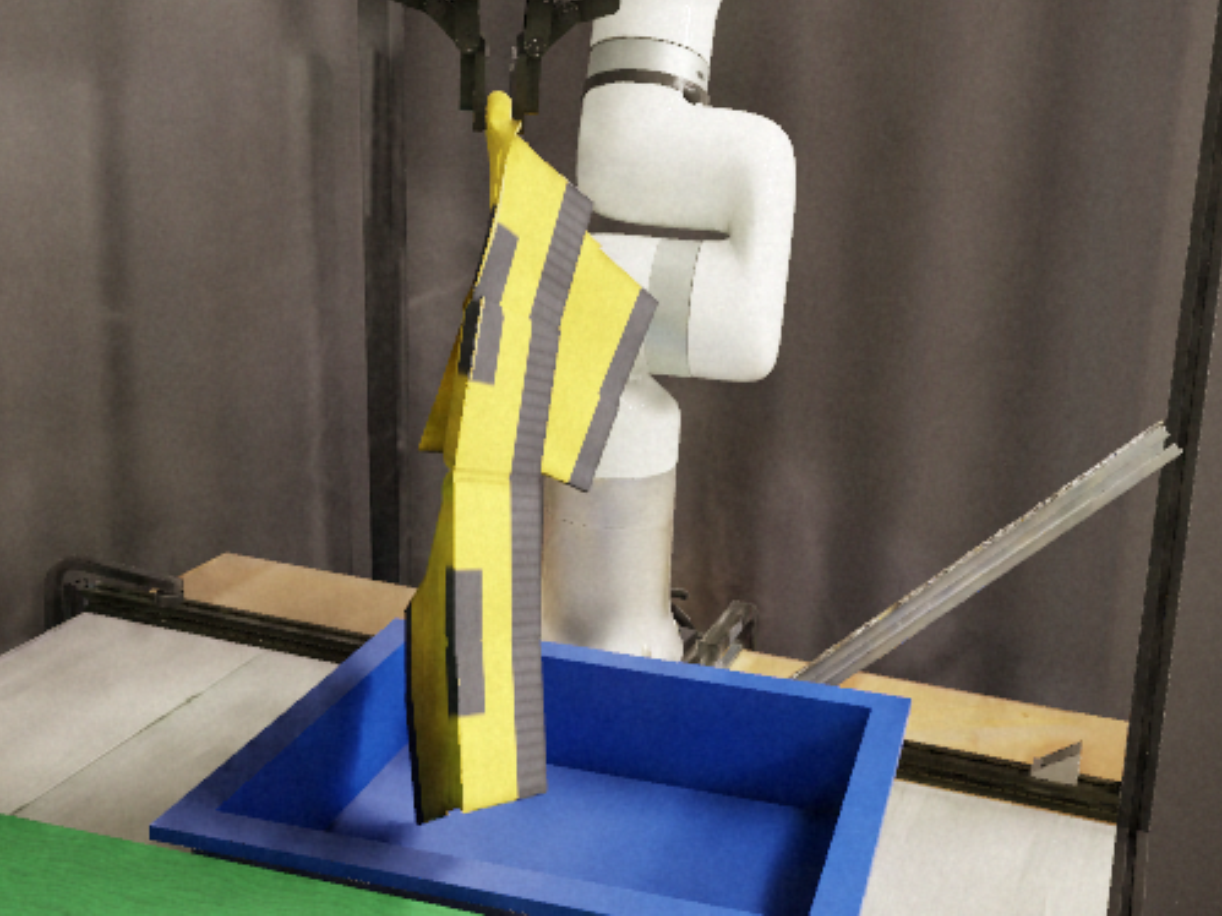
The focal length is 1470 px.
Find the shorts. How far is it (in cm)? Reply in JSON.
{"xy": [549, 346], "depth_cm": 75.9}
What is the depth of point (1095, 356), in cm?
143.7
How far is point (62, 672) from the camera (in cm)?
104.5
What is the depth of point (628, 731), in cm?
93.1
